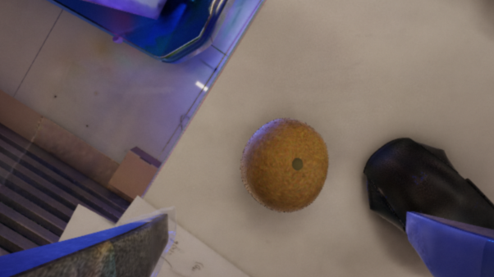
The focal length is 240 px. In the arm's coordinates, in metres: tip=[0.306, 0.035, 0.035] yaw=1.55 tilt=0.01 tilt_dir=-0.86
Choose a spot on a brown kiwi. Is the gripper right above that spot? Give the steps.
Brown kiwi: pixel (291, 166)
Spot straight below the gripper: (284, 192)
Offset right in the image ≈ 0.004 m
Offset up in the image ≈ 0.012 m
Image right, in the arm's axes = (cos(yaw), sin(yaw)) = (cos(1.55), sin(1.55)) = (0.021, 1.000)
Image up, in the arm's axes = (-sin(yaw), cos(yaw)) = (-1.000, 0.021)
Move = offset right × image right + offset up × image up = 0.004 × (0.021, 1.000) + 0.012 × (-1.000, 0.021) = (-0.012, 0.004) m
New position = tip + move = (0.306, 0.035) + (-0.012, 0.004) = (0.294, 0.039) m
Distance to move = √((-0.012)² + 0.004²) = 0.013 m
Lined up (within 0.02 m)? 0.013 < 0.02, so yes
